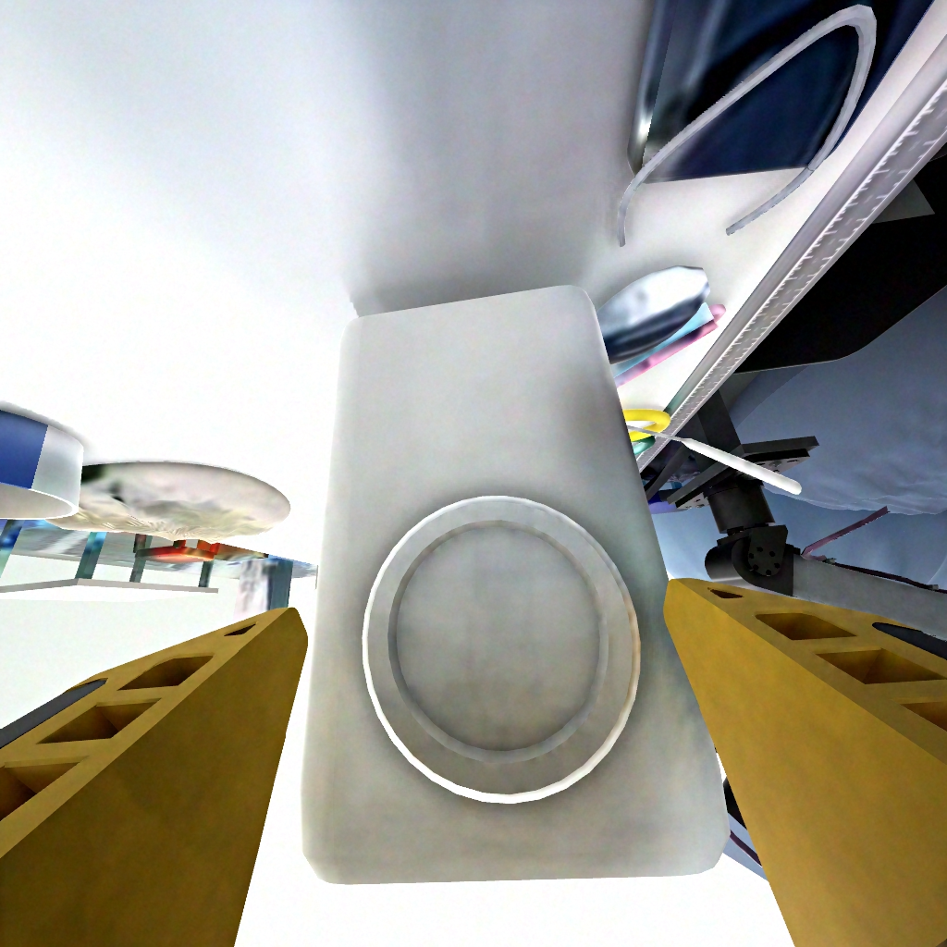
Q: I'm aiming for the cable at (851,18): left or right from here?
A: Right
Q: Shift the hand to face point (742,139): how much over and up or down? A rough figure will do. Don't use digits.
A: Right ten centimetres / up thirteen centimetres
Q: Please state the horizontal and vertical adjustment that aligns the gripper's axis with point (488,402). A rough figure will do. Don't use digits.
A: Right one centimetre / up three centimetres
